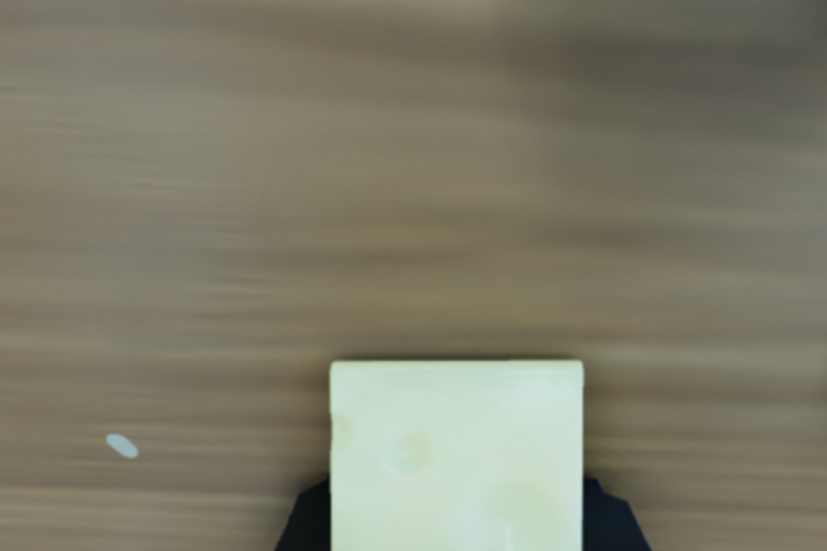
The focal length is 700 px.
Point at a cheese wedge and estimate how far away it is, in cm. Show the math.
Pixel: (441, 548)
Edges: (331, 539), (581, 539)
Apparent size = 581 - 331 = 250 px
Physical size ~ 3.6 cm
Depth = focal length * physical size / apparent size = 700 * 3.6 / 250 = 10.1 cm
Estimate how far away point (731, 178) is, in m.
0.085
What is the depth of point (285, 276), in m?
0.094
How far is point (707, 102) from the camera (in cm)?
7.9
